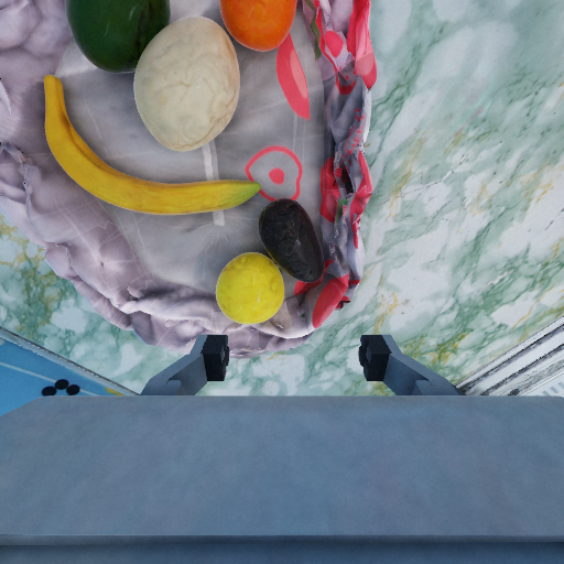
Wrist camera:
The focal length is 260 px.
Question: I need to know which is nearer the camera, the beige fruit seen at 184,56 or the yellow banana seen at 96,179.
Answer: the beige fruit

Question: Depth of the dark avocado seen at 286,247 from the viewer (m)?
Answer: roughly 0.229m

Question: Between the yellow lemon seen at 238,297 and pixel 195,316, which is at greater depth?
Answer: pixel 195,316

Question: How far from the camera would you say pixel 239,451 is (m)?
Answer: roughly 0.073m

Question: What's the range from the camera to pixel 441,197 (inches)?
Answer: roughly 10.2in

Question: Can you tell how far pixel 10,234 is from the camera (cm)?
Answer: roughly 28.5cm

